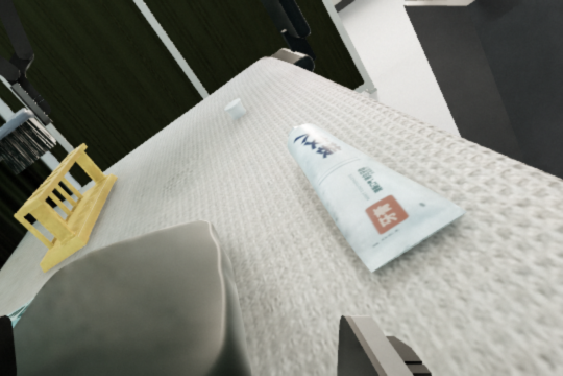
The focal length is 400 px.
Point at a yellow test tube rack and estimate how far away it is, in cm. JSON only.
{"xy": [89, 204], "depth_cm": 63.0}
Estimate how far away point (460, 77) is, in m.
0.50
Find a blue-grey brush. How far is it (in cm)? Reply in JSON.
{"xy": [25, 135], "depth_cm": 27.4}
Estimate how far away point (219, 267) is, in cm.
16.2
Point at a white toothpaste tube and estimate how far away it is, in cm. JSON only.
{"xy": [394, 208], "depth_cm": 21.4}
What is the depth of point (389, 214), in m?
0.21
